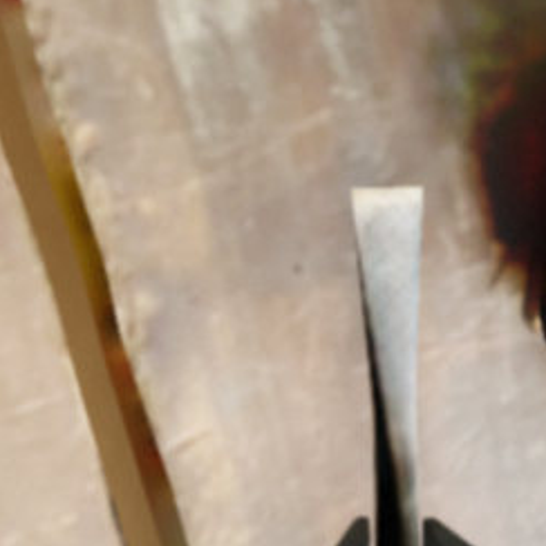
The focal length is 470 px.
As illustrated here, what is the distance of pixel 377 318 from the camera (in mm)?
103

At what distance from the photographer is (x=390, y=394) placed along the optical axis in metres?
0.104

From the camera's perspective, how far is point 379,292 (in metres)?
0.103

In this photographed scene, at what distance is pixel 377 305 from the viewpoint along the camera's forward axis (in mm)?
103
